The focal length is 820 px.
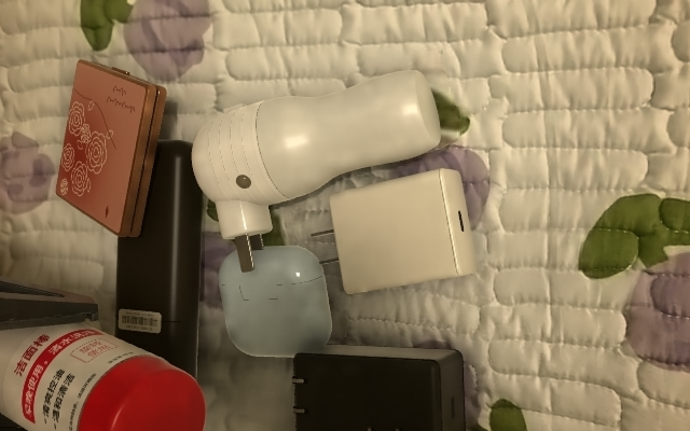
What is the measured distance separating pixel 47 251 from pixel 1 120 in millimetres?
74

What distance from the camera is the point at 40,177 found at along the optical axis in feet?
1.396

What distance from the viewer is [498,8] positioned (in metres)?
0.329

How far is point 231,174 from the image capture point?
34.3cm

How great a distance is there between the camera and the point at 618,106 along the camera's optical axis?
1.018ft

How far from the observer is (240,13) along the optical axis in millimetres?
377

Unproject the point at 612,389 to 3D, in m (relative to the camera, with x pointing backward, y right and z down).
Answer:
(-0.309, 0.100, 0.065)

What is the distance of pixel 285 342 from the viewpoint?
364 millimetres

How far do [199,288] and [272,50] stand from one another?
0.391ft

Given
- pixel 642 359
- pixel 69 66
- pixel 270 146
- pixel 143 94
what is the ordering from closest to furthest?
pixel 642 359 < pixel 270 146 < pixel 143 94 < pixel 69 66

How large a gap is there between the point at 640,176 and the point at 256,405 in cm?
20.3

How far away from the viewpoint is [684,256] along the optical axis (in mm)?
290

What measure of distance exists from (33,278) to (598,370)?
0.284m

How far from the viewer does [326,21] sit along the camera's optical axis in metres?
0.362

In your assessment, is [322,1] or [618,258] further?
[322,1]

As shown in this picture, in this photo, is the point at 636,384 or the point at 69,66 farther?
the point at 69,66

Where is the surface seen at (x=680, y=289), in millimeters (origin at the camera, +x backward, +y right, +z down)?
(-290, 118, 26)
